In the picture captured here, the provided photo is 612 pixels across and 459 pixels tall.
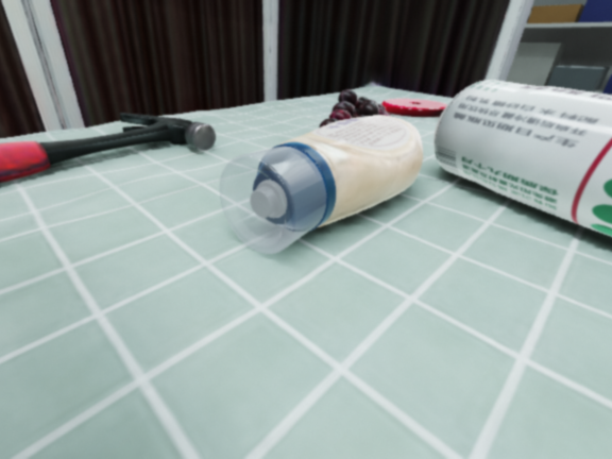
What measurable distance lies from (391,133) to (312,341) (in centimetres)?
14.1

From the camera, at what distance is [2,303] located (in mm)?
116

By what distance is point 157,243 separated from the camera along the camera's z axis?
15.8 cm

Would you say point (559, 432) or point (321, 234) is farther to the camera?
point (321, 234)

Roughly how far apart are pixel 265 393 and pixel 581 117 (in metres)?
0.21

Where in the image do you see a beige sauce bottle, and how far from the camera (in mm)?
[350, 158], 164 mm

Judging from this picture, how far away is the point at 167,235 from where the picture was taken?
16.5 cm

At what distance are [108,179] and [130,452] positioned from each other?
201mm

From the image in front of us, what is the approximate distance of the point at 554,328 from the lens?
128 mm

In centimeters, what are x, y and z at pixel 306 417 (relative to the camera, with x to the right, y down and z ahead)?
(0.0, 5.2, 9.0)

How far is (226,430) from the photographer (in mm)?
84

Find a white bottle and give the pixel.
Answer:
[596,154]

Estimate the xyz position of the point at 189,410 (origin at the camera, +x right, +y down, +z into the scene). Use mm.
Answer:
(-33, 51, 87)

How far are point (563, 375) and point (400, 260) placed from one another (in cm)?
6.9

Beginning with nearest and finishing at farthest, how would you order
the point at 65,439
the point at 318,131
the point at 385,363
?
1. the point at 65,439
2. the point at 385,363
3. the point at 318,131

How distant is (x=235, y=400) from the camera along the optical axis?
0.301ft

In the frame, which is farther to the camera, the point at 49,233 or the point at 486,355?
the point at 49,233

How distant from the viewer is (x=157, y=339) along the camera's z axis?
107 millimetres

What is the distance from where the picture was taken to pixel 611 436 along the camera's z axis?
9.5 centimetres
